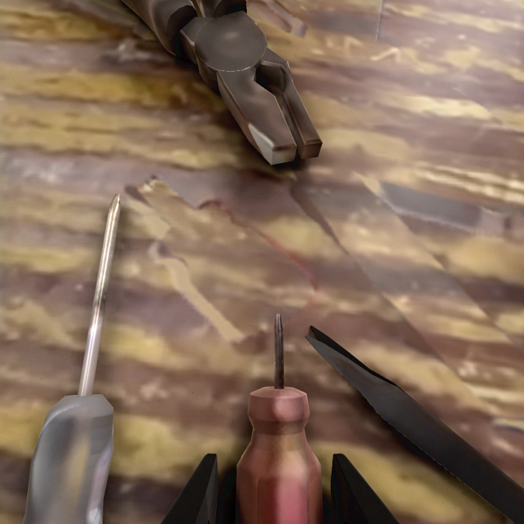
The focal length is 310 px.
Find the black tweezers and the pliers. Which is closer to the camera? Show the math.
Black tweezers: at (508, 499), depth: about 9.2 cm
Pliers: at (215, 43), depth: about 12.2 cm
Depths: 9.2 < 12.2
Closer: black tweezers
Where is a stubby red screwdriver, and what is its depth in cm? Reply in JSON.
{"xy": [273, 497], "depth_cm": 7.6}
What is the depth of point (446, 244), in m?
0.117
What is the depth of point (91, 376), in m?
0.093
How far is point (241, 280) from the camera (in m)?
0.111
